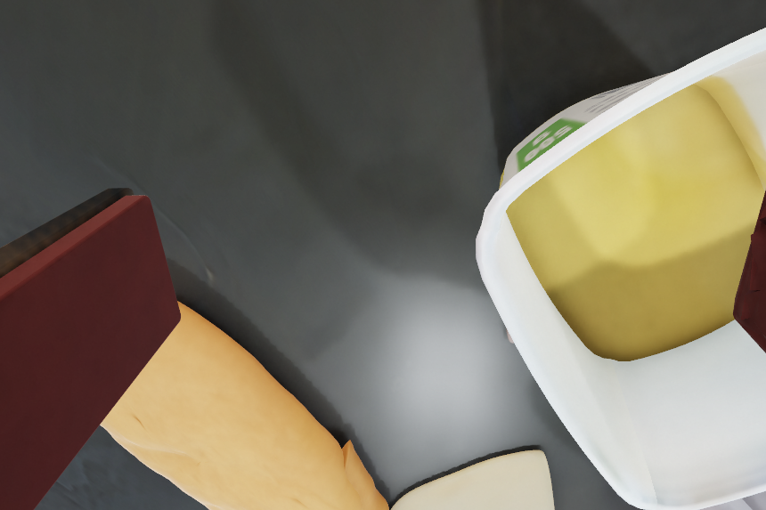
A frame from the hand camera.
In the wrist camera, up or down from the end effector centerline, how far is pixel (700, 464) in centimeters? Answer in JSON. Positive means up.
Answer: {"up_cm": -9.3}
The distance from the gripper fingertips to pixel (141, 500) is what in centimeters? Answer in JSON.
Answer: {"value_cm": 27.8}
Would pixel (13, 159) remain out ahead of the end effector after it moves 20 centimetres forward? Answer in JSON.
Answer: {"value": false}
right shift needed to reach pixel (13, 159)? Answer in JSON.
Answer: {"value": false}
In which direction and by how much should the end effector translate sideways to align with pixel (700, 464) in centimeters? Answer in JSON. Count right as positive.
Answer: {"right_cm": 8.0}
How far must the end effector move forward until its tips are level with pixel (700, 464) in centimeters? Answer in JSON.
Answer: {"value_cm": 4.9}
